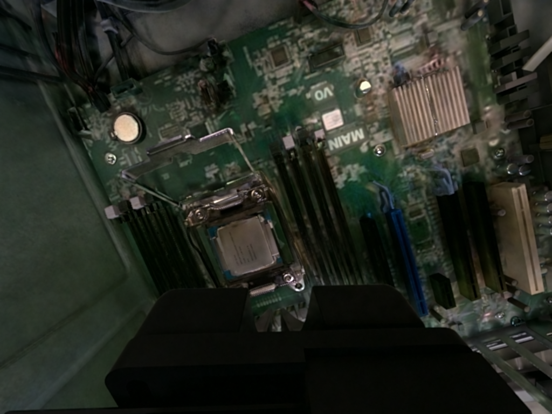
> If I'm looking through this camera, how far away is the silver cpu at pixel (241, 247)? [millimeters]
160 mm
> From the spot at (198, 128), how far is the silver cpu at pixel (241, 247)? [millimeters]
96 mm
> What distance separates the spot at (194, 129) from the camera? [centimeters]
15.4 cm
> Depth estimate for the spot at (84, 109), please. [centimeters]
15.5 cm
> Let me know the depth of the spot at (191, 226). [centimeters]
16.5 cm
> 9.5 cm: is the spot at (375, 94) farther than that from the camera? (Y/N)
Y
